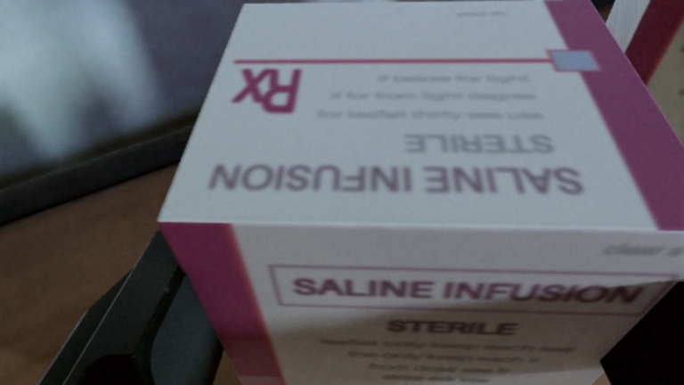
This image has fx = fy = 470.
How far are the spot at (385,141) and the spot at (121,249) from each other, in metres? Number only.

0.178

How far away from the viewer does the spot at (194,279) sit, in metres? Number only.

0.073

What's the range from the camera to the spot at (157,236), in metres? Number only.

0.078

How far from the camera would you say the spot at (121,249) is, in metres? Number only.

0.211

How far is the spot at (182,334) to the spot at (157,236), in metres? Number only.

0.017

